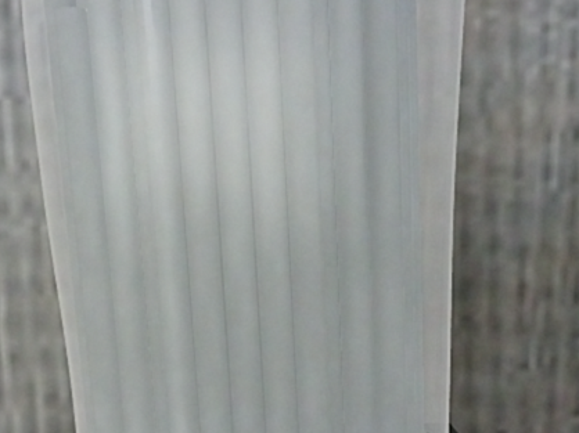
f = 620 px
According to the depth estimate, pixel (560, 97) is 0.184 m from the camera.
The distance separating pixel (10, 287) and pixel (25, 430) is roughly 0.044 m.
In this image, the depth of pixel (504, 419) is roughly 0.186 m.
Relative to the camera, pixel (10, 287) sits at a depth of 0.176 m.
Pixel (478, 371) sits 0.185 m from the camera.
